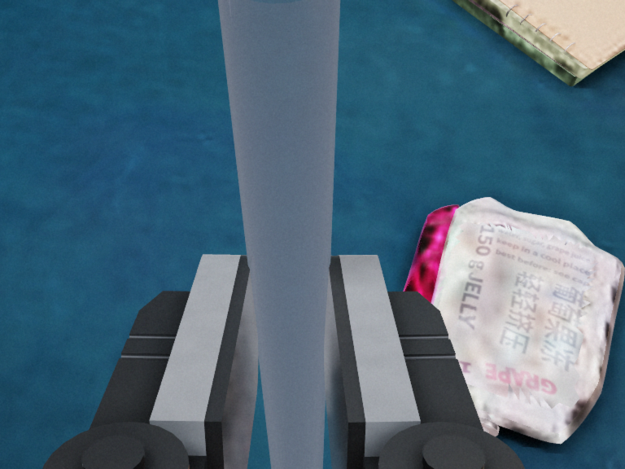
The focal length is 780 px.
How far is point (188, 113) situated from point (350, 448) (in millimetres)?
406

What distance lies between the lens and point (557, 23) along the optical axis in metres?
0.48

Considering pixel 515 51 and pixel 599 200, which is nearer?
pixel 599 200

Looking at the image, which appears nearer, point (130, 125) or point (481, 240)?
point (481, 240)

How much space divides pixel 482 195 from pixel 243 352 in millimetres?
362

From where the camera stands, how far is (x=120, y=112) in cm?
45.9

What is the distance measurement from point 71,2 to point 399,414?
0.49 meters

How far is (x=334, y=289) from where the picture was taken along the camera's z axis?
93 millimetres

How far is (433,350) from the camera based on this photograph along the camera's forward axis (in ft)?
0.29

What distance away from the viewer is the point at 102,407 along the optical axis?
7.8 centimetres

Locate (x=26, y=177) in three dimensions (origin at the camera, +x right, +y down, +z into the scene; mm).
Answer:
(-160, -32, 432)

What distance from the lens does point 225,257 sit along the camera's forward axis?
0.329 feet

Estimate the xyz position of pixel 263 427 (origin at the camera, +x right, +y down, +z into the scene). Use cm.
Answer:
(-2.3, 9.0, 36.2)

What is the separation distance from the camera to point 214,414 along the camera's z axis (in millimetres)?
71

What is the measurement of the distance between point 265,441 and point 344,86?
224 mm

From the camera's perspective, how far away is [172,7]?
506 millimetres

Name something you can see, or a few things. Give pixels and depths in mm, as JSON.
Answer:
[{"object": "notebook", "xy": [477, 13], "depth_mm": 507}]
